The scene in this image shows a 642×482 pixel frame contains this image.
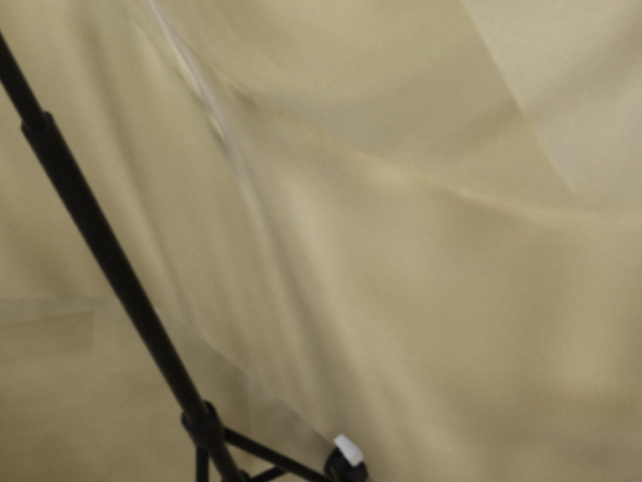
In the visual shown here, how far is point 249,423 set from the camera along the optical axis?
1.416m

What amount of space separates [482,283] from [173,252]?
71.9 cm

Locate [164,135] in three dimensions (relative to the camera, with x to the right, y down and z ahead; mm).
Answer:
(-169, -113, 1064)

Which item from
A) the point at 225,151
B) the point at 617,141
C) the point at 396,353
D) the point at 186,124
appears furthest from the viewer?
the point at 186,124

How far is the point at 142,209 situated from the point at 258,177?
530mm

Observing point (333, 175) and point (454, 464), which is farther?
point (454, 464)

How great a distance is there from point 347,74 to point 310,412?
83.0cm

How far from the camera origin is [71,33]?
43.02 inches

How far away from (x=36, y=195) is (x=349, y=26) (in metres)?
0.932

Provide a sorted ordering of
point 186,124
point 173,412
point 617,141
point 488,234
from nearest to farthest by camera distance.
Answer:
1. point 617,141
2. point 488,234
3. point 186,124
4. point 173,412

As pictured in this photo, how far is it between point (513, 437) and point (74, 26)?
63.2 cm

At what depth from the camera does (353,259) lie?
0.718 m

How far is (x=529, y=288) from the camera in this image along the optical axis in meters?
0.646

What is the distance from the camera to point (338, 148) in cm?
63.1

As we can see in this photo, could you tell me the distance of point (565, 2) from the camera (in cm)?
49.4

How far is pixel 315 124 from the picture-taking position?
24.85 inches

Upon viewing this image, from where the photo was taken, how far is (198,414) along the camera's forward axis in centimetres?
105.0

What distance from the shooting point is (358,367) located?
96.6cm

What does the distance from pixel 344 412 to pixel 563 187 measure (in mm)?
673

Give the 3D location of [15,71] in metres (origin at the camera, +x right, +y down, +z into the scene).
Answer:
(-0.199, -0.111, 0.640)

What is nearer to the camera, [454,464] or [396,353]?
[396,353]

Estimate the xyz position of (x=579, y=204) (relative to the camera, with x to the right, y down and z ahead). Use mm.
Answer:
(148, -21, 578)

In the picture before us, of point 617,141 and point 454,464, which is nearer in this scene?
point 617,141
